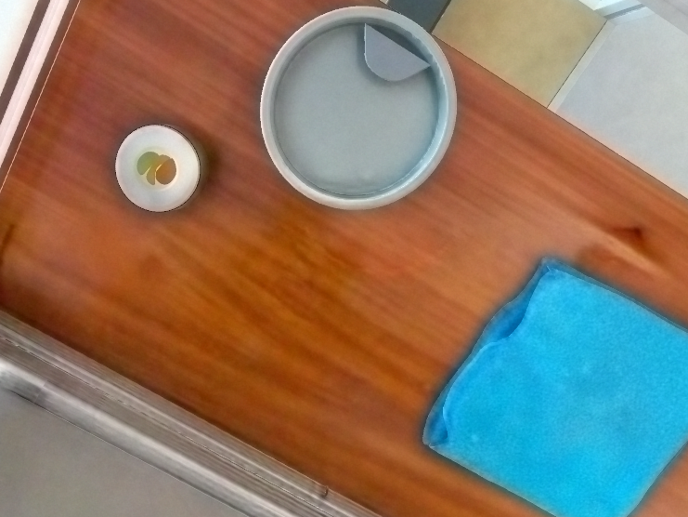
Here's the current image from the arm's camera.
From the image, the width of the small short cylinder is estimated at 38 millimetres.
